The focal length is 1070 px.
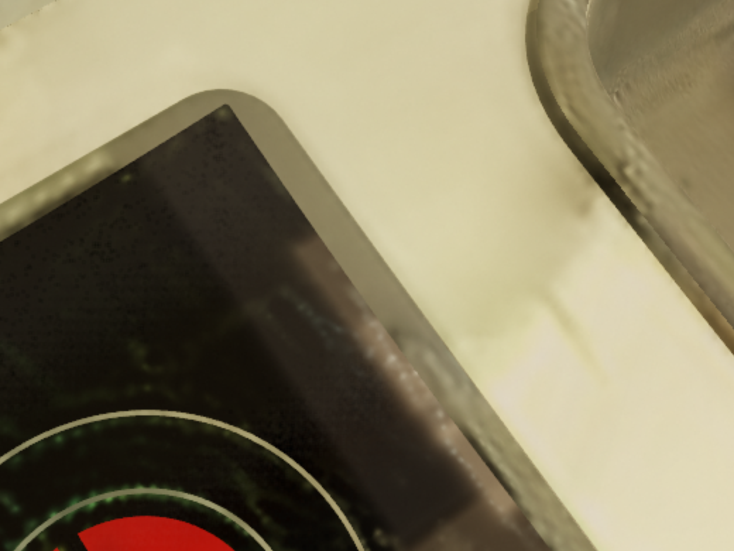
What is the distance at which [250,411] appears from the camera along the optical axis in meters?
0.208

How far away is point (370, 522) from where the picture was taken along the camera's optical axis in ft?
0.670

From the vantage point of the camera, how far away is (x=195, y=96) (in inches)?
8.95

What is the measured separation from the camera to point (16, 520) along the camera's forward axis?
7.82 inches

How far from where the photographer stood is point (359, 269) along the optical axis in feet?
0.717

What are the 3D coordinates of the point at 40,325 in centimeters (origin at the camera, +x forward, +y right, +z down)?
(21.0, -6.5, 1.0)

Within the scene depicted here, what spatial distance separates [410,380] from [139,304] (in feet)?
0.185

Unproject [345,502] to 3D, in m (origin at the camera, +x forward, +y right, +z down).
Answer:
(0.205, -0.004, 0.044)

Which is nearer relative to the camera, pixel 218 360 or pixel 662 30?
pixel 218 360

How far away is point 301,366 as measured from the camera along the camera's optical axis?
0.695 feet

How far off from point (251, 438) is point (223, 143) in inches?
2.46

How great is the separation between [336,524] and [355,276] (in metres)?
0.050

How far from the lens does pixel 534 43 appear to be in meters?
0.239

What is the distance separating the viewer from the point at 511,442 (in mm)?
211

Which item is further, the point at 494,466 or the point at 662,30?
the point at 662,30

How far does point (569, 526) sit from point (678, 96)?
0.156 meters

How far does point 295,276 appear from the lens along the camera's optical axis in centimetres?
21.7

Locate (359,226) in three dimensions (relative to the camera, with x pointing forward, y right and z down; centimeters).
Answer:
(22.3, -0.2, -1.0)

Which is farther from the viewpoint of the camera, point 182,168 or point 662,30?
point 662,30

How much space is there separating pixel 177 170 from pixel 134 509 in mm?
69

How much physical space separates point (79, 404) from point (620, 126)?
12.7cm
